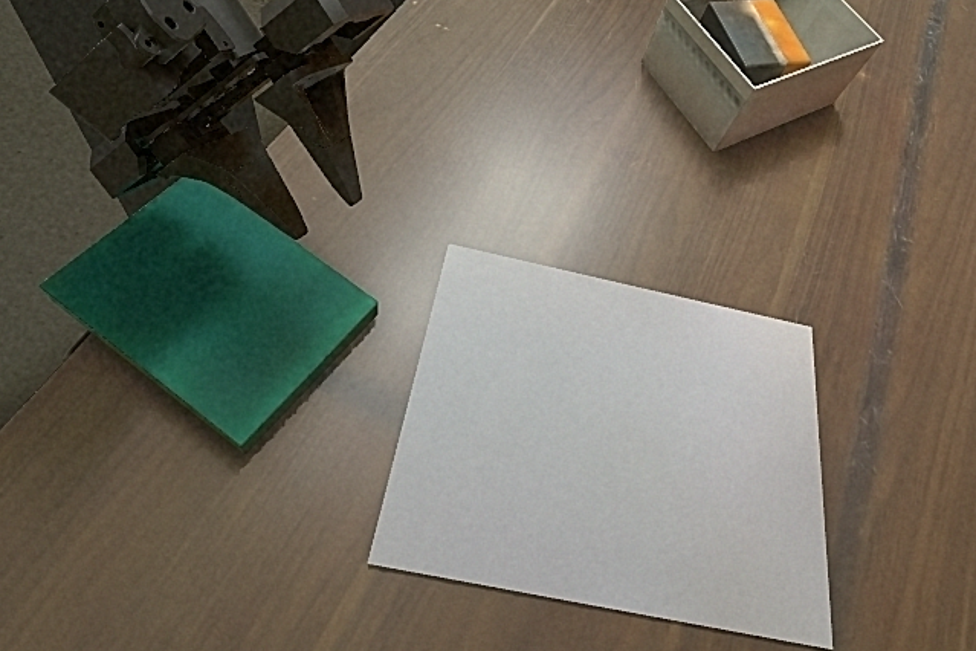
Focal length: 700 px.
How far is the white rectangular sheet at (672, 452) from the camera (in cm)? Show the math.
Actual size ≈ 27.9 cm
Endpoints: (408, 403), (821, 480)
Size in the image = √((821 - 408)² + (480 - 403)²) = 420 px
Depth = focal length · actual size / size in the image = 700 · 27.9 / 420 = 46.5 cm
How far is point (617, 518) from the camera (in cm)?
43.3
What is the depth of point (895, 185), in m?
0.630
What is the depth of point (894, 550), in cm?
46.1
